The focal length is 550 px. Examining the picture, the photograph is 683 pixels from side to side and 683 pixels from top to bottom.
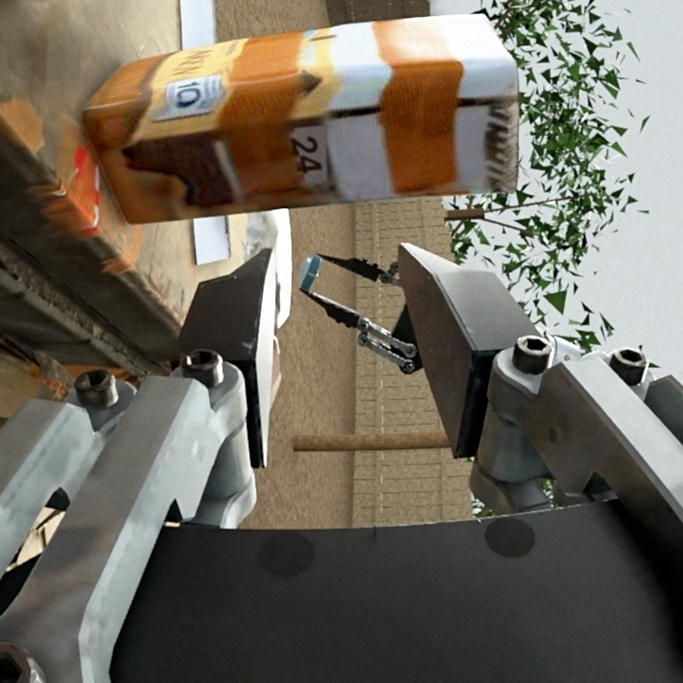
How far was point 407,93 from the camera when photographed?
11.88 inches

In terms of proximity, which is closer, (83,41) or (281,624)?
(281,624)

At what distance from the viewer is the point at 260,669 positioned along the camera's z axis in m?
0.034

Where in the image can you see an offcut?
(14, 382)

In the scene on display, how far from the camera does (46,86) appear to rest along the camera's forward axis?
0.905 feet

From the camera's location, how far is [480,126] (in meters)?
0.317

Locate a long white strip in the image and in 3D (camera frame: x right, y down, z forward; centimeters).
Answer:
(195, 14), at (-15.7, -36.5, 52.2)

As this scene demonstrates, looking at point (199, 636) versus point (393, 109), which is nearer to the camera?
point (199, 636)

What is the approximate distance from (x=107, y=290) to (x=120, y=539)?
0.432m

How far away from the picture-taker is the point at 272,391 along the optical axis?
1.866 m

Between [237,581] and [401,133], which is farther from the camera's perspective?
[401,133]

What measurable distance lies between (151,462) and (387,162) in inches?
12.85

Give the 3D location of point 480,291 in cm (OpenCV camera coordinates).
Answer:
(2.4, -0.8, 9.1)

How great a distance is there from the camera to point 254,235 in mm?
1426

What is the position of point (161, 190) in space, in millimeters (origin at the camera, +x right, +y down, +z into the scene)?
(-126, -106, 361)

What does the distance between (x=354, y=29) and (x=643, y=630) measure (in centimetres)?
38.8

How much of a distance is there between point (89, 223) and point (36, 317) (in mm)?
133

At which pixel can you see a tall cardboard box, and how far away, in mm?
(330, 101), 307 mm

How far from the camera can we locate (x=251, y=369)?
2.93 inches

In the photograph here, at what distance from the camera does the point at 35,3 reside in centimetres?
25.2
